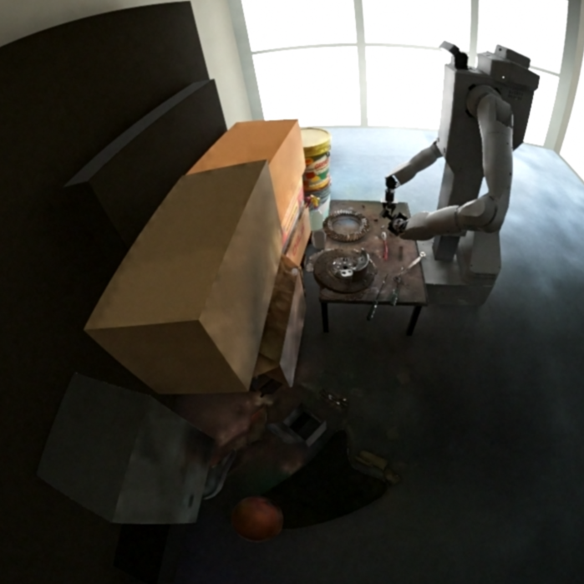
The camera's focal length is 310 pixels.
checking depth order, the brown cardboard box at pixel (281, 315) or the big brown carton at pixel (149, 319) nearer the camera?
the big brown carton
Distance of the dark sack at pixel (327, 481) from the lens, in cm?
~121.0 cm
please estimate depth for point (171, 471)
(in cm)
~90.2 cm
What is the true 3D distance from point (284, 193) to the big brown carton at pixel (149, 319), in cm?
~104.9 cm
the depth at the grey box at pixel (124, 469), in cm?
~67.7 cm
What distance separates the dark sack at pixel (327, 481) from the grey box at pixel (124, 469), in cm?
~89.7 cm
